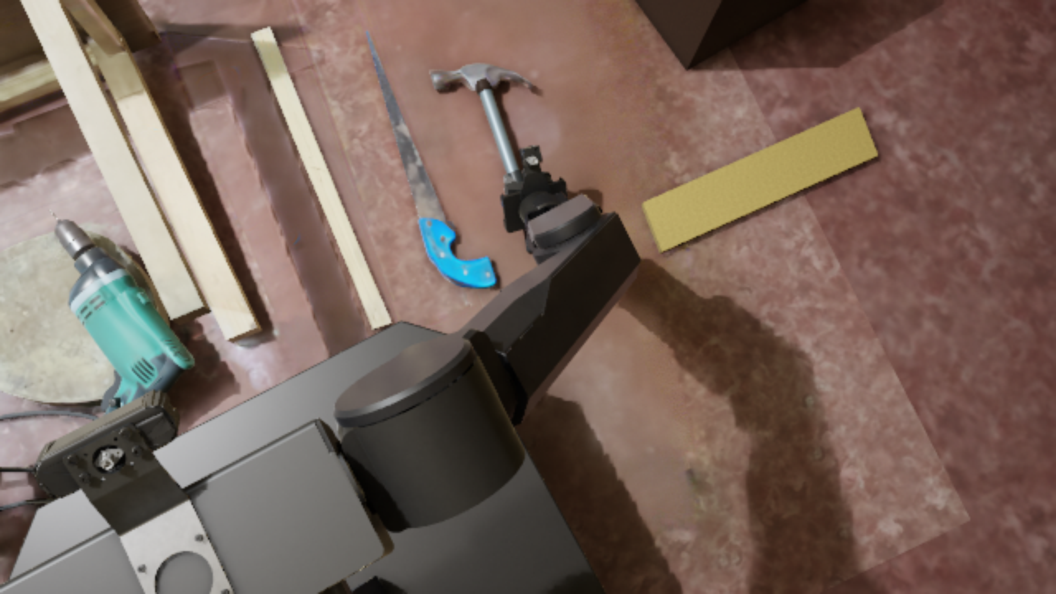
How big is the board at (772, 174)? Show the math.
True size ~ 41.5 cm
Opposite edges: (650, 229), (869, 132)
Size in the image = sqrt((869 - 650)**2 + (229 - 132)**2) = 240 px
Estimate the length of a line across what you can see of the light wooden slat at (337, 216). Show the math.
True size ~ 53.8 cm
Opposite edges: (260, 29), (382, 326)
Size in the image = sqrt((382 - 260)**2 + (326 - 29)**2) = 321 px
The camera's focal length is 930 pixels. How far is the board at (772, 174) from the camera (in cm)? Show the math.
Depth = focal length * true size / size in the image = 930 * 41.5 / 240 = 160.8 cm
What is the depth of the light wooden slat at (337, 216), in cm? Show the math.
Depth = focal length * true size / size in the image = 930 * 53.8 / 321 = 155.9 cm
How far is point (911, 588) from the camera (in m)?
1.407
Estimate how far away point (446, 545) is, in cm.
113.0
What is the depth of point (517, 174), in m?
1.479
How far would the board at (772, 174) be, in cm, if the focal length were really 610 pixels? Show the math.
Depth = focal length * true size / size in the image = 610 * 41.5 / 240 = 105.5 cm
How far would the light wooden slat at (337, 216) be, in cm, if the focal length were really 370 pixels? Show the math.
Depth = focal length * true size / size in the image = 370 * 53.8 / 321 = 62.0 cm
